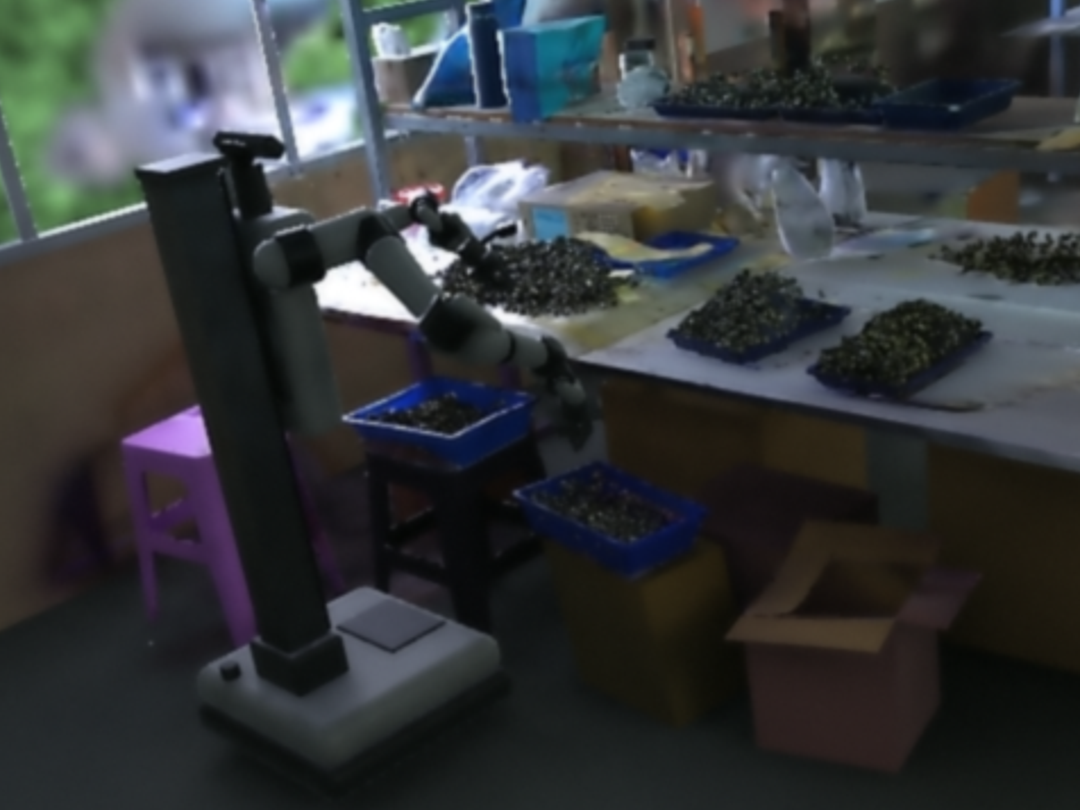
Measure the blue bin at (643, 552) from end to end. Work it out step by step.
Actual size ~ 36.4 cm
Edge pixels: (535, 483), (689, 551)
Size in the image = sqrt((689 - 535)**2 + (551 - 483)**2) = 168 px
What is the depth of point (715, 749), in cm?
300.5
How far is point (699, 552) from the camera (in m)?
3.019
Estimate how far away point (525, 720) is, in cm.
318.4
